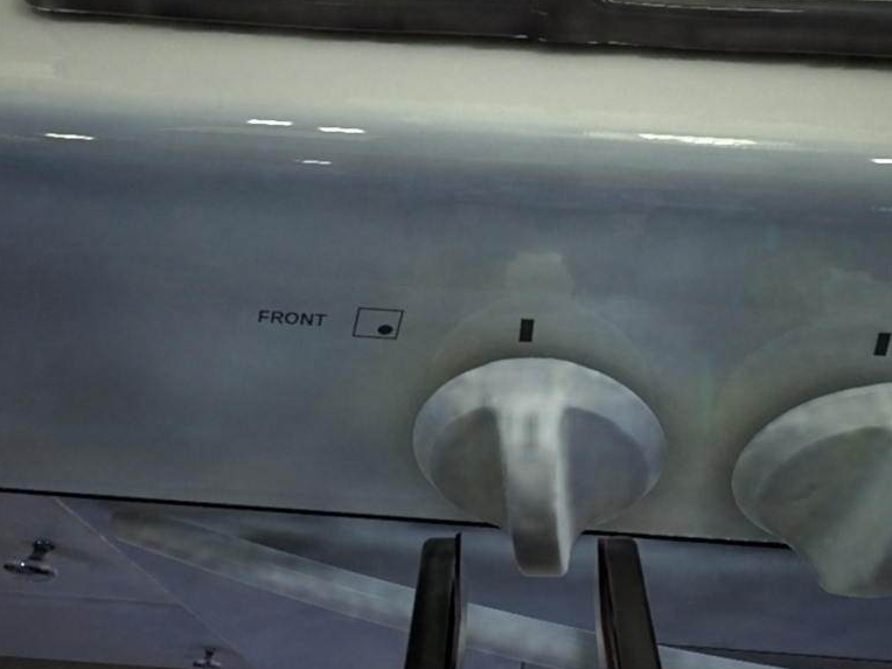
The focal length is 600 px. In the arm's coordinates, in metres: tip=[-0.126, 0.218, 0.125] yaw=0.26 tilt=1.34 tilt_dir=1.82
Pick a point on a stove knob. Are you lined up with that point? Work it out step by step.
Stove knob: at (852, 525)
Going straight down, the gripper lands at: (518, 655)
Offset right in the image ≈ 0.070 m
Offset up in the image ≈ 0.008 m
Image right, in the arm's axes = (cos(yaw), sin(yaw)) = (cos(0.26), sin(0.26)) = (0.966, 0.257)
Image up, in the arm's axes = (-sin(yaw), cos(yaw)) = (-0.257, 0.966)
Move = offset right * image right + offset up * image up = 0.070 * (0.966, 0.257) + 0.008 * (-0.257, 0.966) = (0.066, 0.026) m
Goal = tip + move = (-0.126, 0.218) + (0.066, 0.026) = (-0.060, 0.244) m
Length of the move = sqrt(0.066^2 + 0.026^2) = 0.071 m
Lined up (within 0.02 m)? 0.071 >= 0.02, so no
